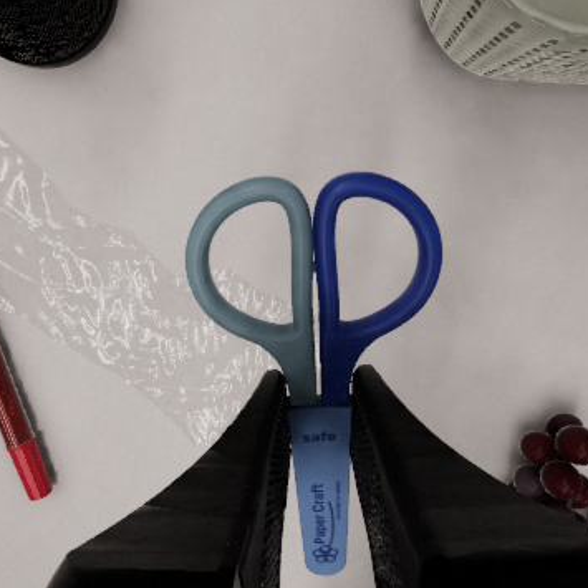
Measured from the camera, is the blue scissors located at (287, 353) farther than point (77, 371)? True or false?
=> false
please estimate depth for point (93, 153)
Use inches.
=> 9.0 inches
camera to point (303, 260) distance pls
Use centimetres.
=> 9.4 centimetres
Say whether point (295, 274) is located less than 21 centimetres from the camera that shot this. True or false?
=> true
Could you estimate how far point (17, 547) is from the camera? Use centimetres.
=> 27.6 centimetres
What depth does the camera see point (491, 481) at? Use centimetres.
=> 6.2 centimetres
